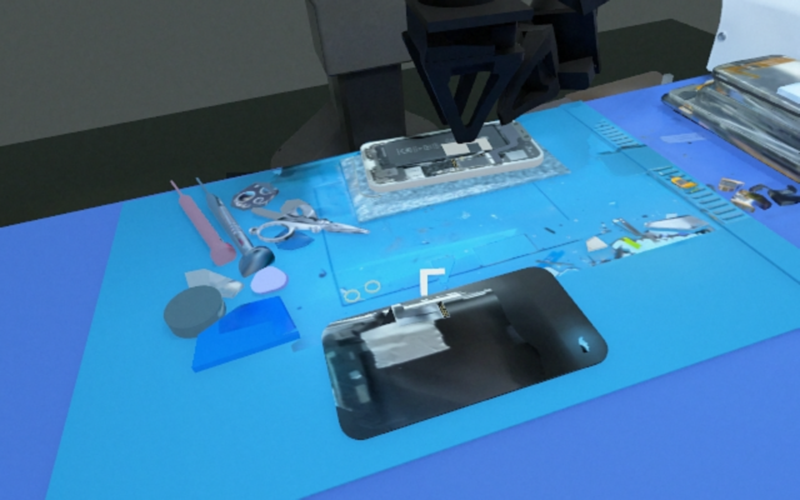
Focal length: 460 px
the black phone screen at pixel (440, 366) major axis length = 0.145 meters
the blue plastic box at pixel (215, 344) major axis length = 0.055 meters
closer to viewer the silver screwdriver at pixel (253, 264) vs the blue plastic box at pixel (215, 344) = the blue plastic box
